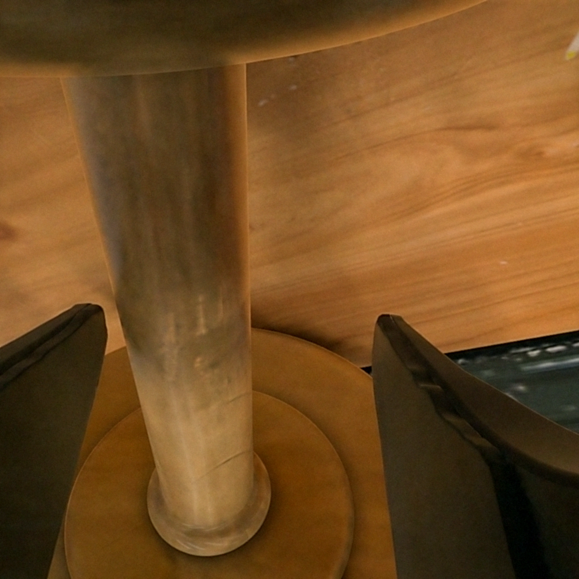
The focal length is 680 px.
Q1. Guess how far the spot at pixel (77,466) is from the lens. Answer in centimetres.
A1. 21.6 centimeters

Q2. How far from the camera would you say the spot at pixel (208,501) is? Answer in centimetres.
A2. 17.5 centimeters

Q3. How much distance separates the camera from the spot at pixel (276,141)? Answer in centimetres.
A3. 18.8 centimeters

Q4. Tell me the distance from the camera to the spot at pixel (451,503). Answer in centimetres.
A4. 8.8 centimeters

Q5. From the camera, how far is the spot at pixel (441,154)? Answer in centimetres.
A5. 17.9 centimeters

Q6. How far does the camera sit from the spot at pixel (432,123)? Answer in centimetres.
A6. 17.3 centimeters

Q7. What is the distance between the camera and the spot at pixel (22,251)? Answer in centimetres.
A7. 25.6 centimeters

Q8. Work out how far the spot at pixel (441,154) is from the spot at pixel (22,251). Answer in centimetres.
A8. 16.2 centimeters

